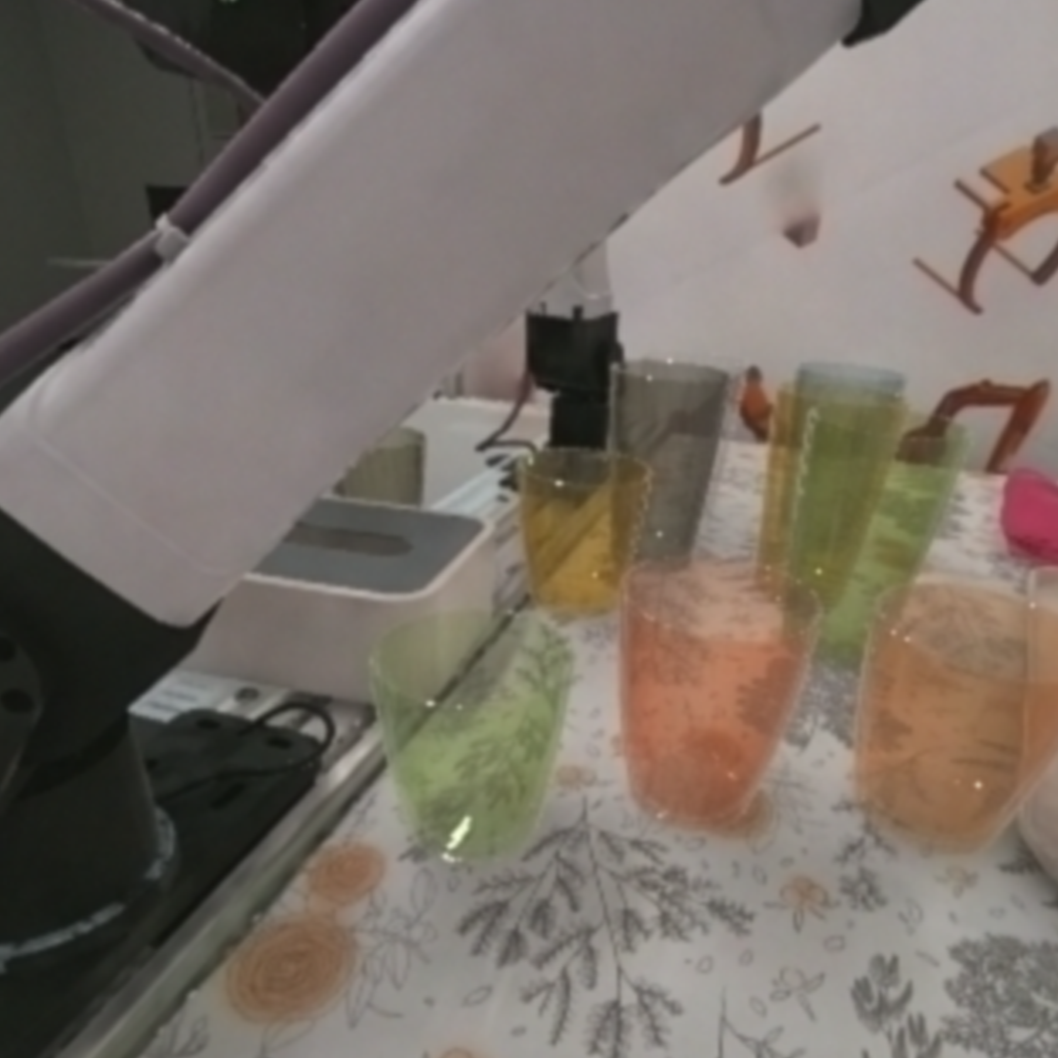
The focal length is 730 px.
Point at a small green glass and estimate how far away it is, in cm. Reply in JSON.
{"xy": [500, 740], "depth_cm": 24.5}
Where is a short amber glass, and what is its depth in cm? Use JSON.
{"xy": [598, 540], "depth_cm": 43.7}
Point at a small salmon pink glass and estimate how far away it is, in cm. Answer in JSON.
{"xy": [717, 649], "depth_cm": 24.9}
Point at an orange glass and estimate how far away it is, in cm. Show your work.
Location: (985, 662)
Opposite edges: (922, 848), (1007, 593)
Span in the image = sqrt((1007 - 922)^2 + (848 - 593)^2) = 269 px
Actual span ≈ 11.5 cm
Distance from the camera = focal length * actual span / span in the image = 730 * 11.5 / 269 = 31.2 cm
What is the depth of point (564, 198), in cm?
15.0
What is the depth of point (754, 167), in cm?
87.9
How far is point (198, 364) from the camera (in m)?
0.151
